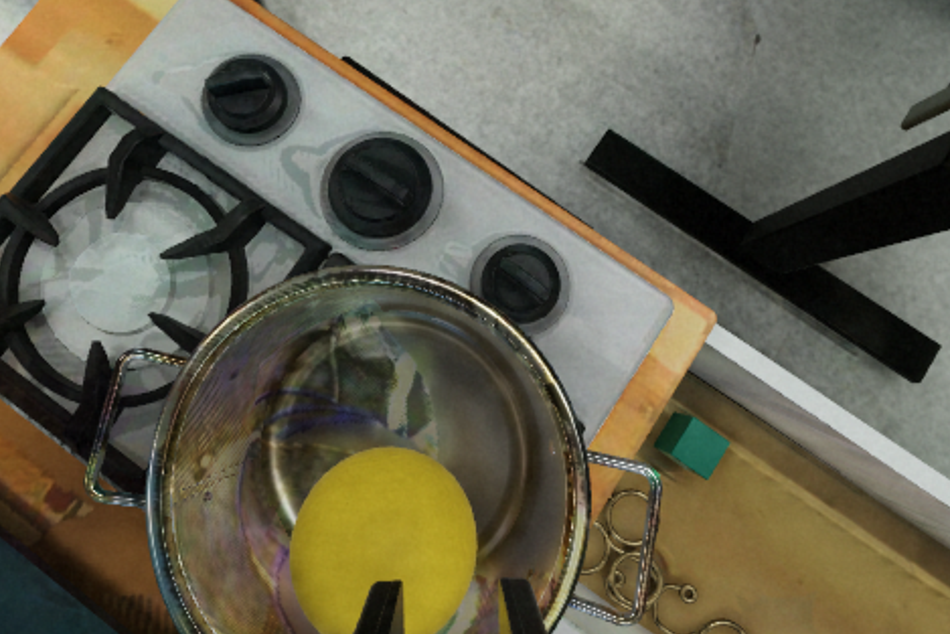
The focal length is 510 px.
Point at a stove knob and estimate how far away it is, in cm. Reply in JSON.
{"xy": [258, 106], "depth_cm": 23.9}
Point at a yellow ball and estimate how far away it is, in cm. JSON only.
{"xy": [373, 541], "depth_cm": 14.5}
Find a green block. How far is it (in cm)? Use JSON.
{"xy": [683, 440], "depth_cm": 30.6}
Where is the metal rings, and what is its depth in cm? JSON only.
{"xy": [622, 553], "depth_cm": 32.0}
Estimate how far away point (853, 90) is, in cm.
87.9
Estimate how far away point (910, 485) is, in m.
0.258
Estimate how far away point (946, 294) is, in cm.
83.0
